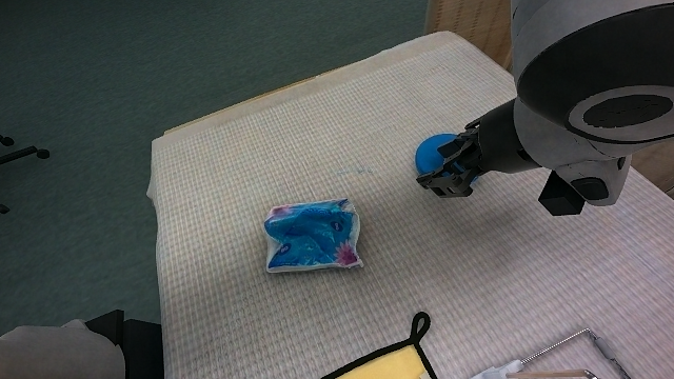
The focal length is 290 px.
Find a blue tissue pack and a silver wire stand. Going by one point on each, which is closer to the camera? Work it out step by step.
Blue tissue pack: at (289, 230), depth: about 40.6 cm
Silver wire stand: at (489, 374), depth: about 29.8 cm
Comparison: 29.8 < 40.6
Closer: silver wire stand
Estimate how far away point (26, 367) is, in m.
0.280
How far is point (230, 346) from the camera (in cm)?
36.7
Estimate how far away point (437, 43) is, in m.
0.635
